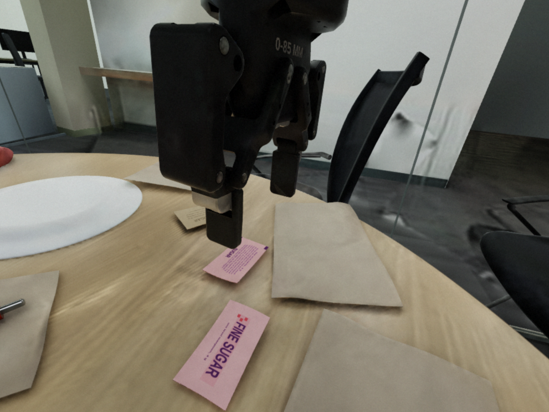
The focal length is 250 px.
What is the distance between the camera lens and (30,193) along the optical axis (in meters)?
0.294

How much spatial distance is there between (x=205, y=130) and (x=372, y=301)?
0.606 ft

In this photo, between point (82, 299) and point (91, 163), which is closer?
point (82, 299)

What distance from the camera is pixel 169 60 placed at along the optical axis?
3.44 inches

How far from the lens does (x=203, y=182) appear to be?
0.099 metres

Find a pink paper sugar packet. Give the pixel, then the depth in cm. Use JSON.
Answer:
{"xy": [243, 254], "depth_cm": 23.9}

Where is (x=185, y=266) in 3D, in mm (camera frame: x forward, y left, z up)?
(226, 80, -54)

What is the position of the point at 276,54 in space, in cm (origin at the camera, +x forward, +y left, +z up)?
(12.3, -0.1, 7.4)

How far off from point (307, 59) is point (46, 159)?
0.482m

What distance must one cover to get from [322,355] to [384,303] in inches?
2.88

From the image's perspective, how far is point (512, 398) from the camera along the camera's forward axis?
0.152m

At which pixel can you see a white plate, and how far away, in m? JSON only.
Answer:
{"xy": [22, 233], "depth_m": 0.235}

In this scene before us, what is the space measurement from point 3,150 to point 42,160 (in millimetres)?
46

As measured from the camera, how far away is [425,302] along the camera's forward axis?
0.212m

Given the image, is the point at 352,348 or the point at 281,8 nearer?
the point at 281,8

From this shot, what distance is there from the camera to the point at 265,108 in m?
0.122

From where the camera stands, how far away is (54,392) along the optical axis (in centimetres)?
13.4

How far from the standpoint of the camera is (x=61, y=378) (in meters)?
0.140

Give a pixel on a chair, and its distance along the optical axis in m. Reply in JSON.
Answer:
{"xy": [363, 123], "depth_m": 0.763}
